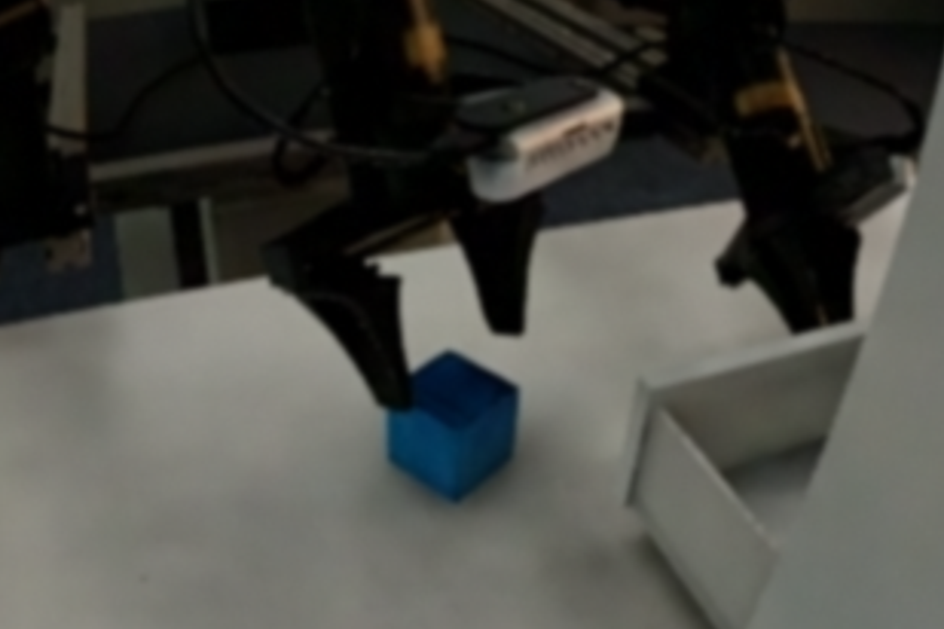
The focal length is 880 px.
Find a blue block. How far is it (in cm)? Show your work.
Position in the image: (447, 407)
Opposite edges: (418, 479), (491, 369)
Size in pixels = √((491 − 418)² + (479 − 369)²) = 132 px
Physical size ≈ 6.9 cm
Depth = focal length × physical size ÷ size in pixels = 880 × 6.9 ÷ 132 = 46.0 cm
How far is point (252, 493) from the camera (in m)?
0.450
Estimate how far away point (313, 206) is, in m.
0.976
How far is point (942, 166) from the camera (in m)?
0.186
